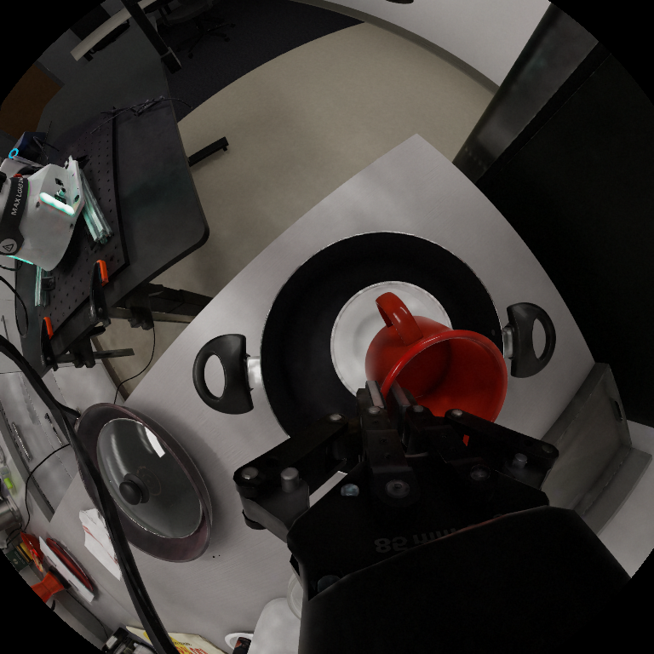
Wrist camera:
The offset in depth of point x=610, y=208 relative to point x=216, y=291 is -1.11 m.
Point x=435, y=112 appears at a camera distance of 1.26 m.
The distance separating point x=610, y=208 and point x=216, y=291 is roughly 1.45 m.
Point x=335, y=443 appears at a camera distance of 0.11 m.
